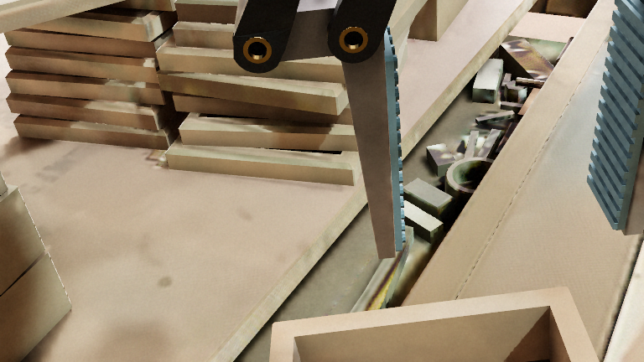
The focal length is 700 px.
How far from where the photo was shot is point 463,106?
656 mm

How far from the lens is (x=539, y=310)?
0.30 meters

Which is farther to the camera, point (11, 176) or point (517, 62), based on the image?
point (517, 62)

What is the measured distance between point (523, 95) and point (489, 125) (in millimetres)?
53

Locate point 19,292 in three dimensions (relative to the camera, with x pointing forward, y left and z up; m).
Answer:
(0.338, 0.146, -0.054)

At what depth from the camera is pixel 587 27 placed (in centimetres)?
60.2

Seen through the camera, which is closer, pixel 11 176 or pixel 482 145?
pixel 11 176

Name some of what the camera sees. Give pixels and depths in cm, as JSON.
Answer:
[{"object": "flat wooden slab", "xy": [283, 96], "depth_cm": 42.5}, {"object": "flat rectangular slab", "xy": [33, 105], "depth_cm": 51.4}]

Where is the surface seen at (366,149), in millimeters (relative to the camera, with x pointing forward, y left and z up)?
(169, -11, 8)

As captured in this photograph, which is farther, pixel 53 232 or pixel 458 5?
pixel 458 5

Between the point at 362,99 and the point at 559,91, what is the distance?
0.40 meters

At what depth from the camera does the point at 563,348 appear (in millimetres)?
278

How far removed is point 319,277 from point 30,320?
20.2 centimetres

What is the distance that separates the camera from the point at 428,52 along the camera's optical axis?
572 millimetres

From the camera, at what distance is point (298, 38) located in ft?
0.49

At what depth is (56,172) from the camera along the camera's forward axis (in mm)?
484

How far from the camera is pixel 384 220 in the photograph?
183 mm

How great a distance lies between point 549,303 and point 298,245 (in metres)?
0.15
